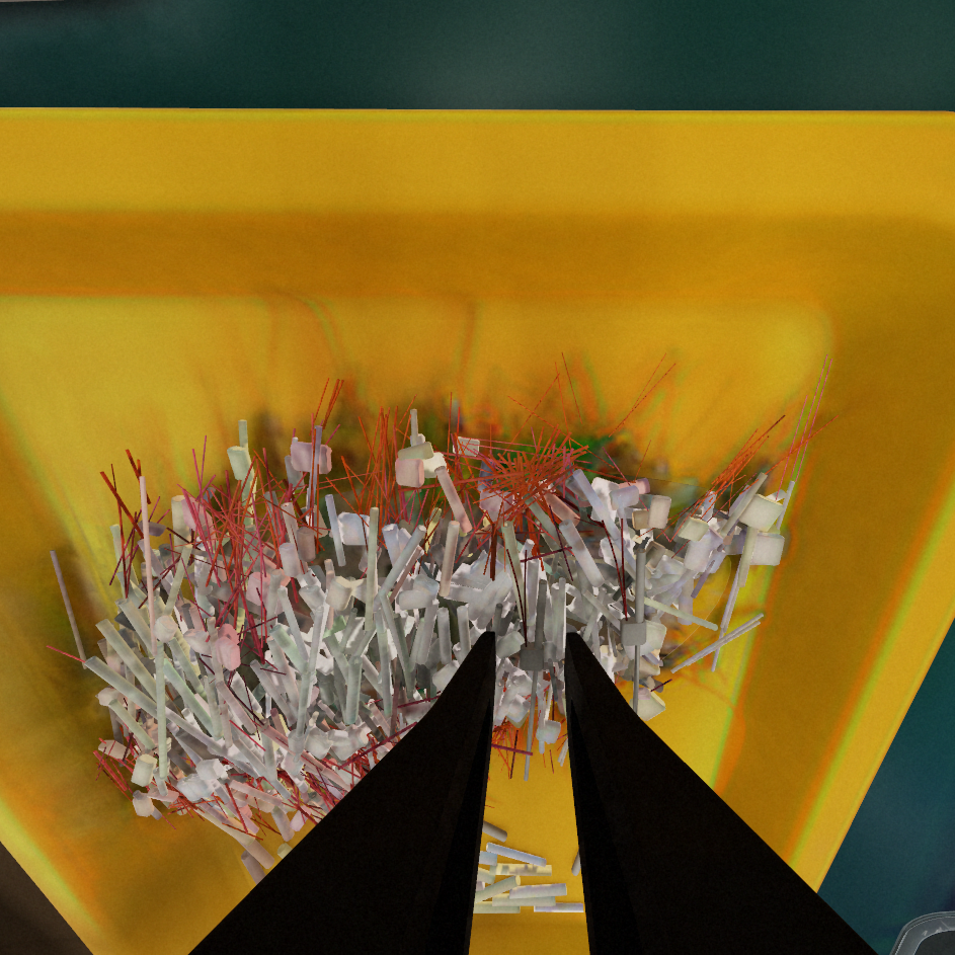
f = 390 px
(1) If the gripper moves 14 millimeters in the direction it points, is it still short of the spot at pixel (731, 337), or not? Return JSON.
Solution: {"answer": true}
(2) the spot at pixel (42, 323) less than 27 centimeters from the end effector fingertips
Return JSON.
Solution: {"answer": true}
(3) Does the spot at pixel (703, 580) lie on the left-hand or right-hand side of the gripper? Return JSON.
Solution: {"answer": "right"}
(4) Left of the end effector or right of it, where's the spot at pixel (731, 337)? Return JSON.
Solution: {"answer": "right"}
